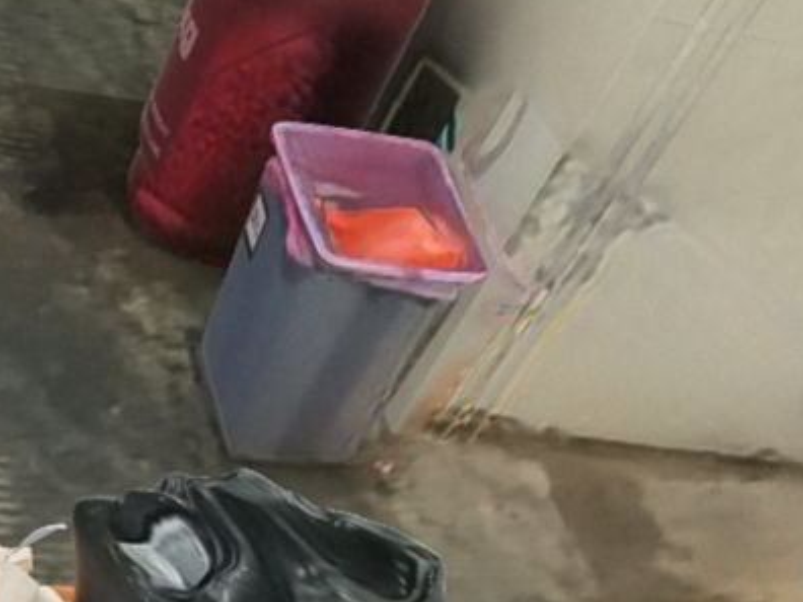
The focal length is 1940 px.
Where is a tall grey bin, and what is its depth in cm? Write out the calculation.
Pixel: (315, 400)
Opposite edges: (223, 283), (391, 400)
Size in pixels = √((391 − 223)² + (400 − 283)²) = 205 px
Physical size ≈ 27.8 cm
Distance from the camera = focal length × physical size / size in pixels = 1940 × 27.8 / 205 = 263.1 cm
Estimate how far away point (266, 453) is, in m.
2.63
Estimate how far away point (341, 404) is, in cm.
257.3
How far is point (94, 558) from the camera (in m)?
1.25
